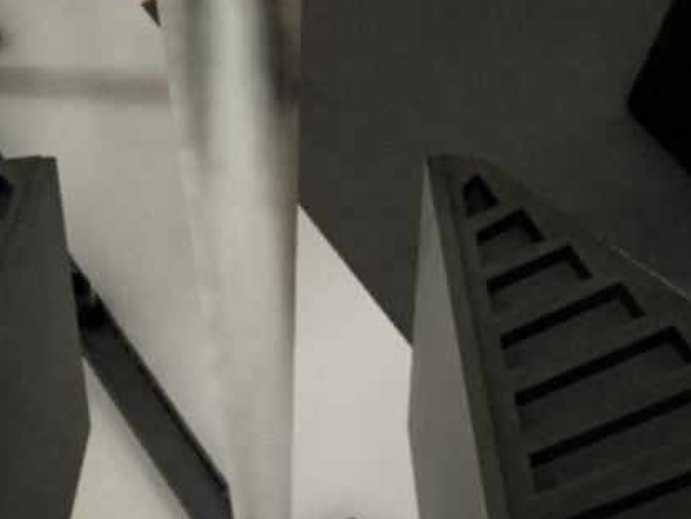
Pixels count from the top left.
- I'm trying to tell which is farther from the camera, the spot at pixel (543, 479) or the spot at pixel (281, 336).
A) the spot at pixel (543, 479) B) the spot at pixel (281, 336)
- B)
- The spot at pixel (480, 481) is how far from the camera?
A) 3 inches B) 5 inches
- A)
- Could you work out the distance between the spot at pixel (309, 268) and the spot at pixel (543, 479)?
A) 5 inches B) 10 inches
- B)
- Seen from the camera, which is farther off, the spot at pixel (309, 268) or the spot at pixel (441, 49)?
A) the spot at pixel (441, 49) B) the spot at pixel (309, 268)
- A)
